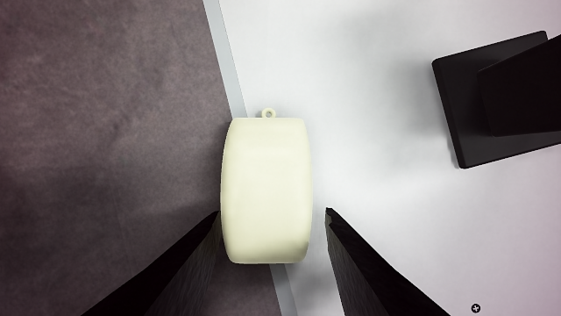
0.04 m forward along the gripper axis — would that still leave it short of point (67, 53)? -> Yes
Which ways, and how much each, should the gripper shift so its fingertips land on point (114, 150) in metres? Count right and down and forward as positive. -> (-0.087, -0.021, 0.030)
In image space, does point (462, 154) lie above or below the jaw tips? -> Above
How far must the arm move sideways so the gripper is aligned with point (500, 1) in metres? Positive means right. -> 0.122
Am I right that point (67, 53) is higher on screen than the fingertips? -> Yes
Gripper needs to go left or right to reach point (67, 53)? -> left
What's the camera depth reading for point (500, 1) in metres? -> 0.121
